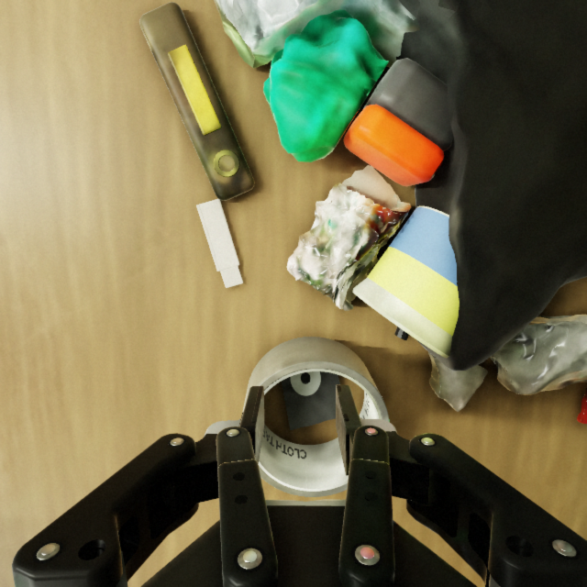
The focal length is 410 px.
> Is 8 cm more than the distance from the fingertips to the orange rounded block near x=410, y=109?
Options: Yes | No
No
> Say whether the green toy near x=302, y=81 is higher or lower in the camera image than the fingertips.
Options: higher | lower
higher
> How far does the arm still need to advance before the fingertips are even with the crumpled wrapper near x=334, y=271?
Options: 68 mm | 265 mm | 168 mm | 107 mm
68 mm
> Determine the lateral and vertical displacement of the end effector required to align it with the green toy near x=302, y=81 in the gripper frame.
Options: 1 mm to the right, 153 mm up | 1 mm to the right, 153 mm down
1 mm to the right, 153 mm up
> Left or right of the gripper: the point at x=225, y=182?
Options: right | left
left
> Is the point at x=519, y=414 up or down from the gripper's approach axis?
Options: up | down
down
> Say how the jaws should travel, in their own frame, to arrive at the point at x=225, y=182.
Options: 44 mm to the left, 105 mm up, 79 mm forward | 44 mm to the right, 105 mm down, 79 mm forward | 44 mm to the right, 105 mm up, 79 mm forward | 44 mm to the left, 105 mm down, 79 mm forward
44 mm to the left, 105 mm up, 79 mm forward
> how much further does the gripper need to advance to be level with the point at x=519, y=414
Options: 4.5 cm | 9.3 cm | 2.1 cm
9.3 cm
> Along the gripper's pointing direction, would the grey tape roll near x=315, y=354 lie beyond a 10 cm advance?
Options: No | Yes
No
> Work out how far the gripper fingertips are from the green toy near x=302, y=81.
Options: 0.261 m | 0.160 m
0.160 m
